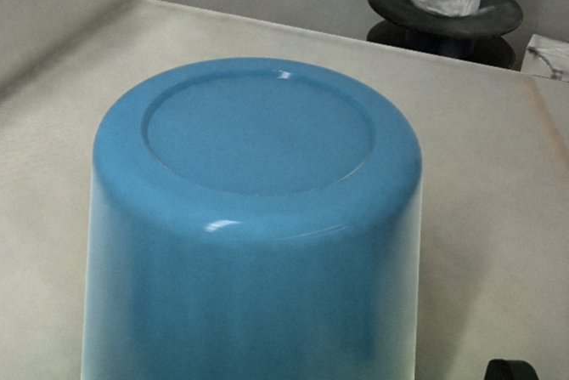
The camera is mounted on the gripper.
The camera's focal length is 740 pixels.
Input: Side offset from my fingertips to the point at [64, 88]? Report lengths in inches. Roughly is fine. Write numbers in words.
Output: Three inches to the left.
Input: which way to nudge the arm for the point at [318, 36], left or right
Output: Right.
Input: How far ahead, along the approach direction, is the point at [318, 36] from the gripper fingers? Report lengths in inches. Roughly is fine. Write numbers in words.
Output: Nine inches.
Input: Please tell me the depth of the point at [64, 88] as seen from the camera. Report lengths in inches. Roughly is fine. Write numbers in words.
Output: Twelve inches.
